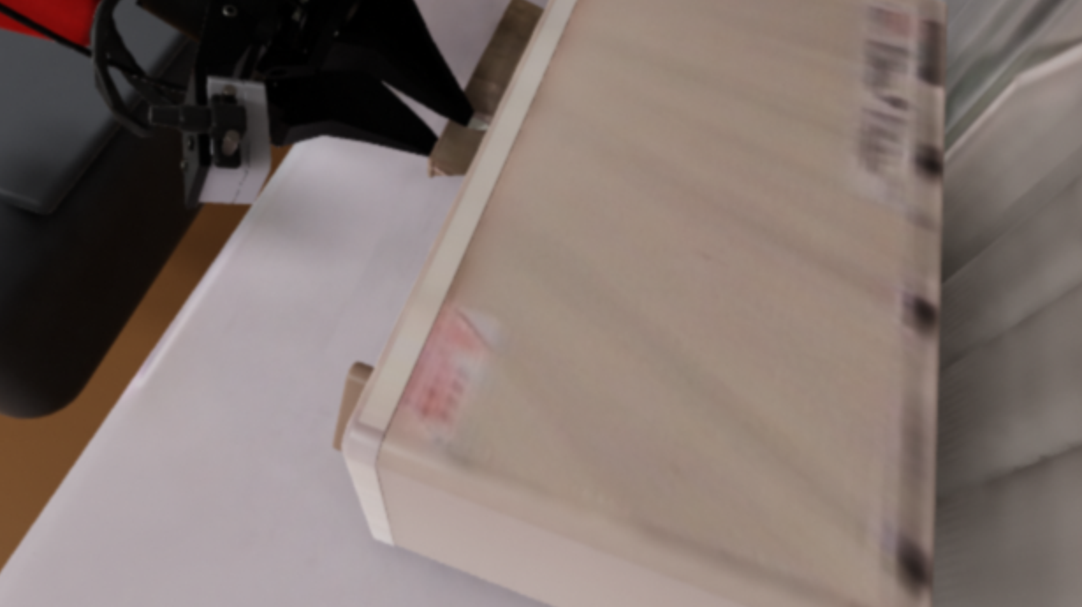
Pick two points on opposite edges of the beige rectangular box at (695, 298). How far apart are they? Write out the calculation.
True size ≈ 21.0 cm
Endpoints: (441, 225), (939, 368)
Size in the image = √((939 - 441)² + (368 - 225)²) = 518 px
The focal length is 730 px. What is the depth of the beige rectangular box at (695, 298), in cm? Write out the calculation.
Distance from the camera = focal length · true size / size in the image = 730 · 21.0 / 518 = 29.6 cm
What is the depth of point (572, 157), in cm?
33.2
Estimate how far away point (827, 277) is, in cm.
30.9
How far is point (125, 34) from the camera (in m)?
0.689
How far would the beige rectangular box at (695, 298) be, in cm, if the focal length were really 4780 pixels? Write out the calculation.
Distance from the camera = focal length · true size / size in the image = 4780 · 21.0 / 518 = 193.8 cm
